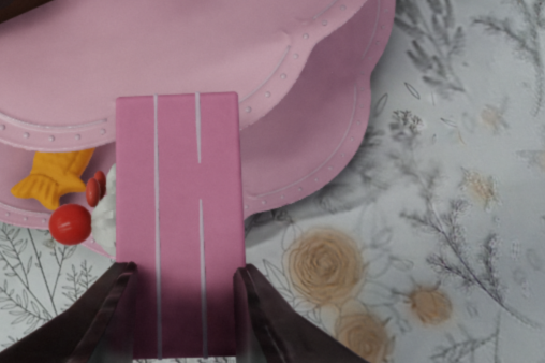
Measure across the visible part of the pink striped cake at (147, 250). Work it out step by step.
Physical span ≈ 6.5 cm
Endpoints: (140, 95), (152, 358)
Span in the image = √((152 - 140)² + (358 - 95)²) = 263 px
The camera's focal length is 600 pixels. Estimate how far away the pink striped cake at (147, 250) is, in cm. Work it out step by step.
Depth = focal length · physical span / span in the image = 600 · 6.5 / 263 = 14.8 cm
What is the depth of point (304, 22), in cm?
20.9
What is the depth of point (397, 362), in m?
0.297
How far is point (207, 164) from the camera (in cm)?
14.8
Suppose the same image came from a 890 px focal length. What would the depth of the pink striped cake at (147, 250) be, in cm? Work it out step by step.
Depth = focal length · physical span / span in the image = 890 · 6.5 / 263 = 22.0 cm
